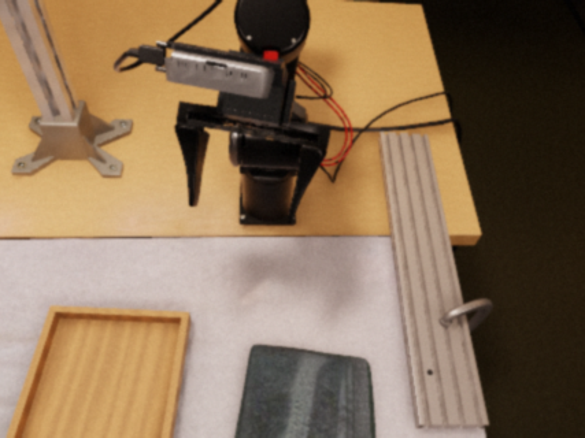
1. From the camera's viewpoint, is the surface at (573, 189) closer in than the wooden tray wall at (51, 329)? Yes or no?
No.
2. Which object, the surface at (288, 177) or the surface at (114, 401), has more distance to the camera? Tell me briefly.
Probably the surface at (288, 177).
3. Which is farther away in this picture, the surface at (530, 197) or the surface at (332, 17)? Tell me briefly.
The surface at (530, 197) is deeper.
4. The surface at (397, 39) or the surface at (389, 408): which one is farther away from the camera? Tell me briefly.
I'd go with the surface at (397, 39).
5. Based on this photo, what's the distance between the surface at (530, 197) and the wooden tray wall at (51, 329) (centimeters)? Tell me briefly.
It's about 163.3 cm.
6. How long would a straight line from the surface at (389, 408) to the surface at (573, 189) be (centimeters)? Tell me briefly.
approx 155.2 cm
